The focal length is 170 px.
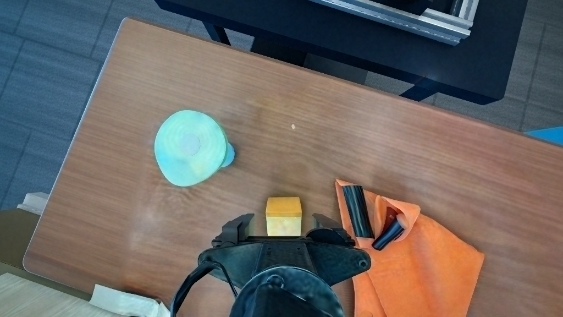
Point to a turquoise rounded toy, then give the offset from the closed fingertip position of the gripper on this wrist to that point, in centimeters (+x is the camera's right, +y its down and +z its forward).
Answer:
(192, 142), offset (-7.3, -7.8, -2.7)

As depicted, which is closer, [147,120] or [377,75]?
[147,120]

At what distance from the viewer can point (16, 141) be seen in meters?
1.01

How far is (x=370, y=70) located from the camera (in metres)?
0.27

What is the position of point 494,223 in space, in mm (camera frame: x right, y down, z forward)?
(253, 77, 207)

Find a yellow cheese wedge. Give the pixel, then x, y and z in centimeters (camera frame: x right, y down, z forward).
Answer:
[287, 208], at (0.6, 5.2, 18.2)

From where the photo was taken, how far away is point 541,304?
0.20 meters

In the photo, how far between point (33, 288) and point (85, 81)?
1345mm

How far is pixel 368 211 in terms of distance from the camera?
0.649ft

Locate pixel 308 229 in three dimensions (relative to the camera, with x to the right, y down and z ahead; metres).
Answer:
(0.033, 0.085, 0.209)

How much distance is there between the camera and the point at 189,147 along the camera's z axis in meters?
0.14

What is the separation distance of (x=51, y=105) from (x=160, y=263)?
1512mm

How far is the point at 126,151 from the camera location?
0.22 m

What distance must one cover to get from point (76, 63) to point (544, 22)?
2765 mm

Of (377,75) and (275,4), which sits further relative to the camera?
(377,75)

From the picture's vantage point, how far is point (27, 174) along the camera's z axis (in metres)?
1.00

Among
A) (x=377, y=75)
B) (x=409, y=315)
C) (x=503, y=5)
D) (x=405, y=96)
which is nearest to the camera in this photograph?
(x=409, y=315)

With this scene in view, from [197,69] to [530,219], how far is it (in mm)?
445

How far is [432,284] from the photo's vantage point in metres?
0.19
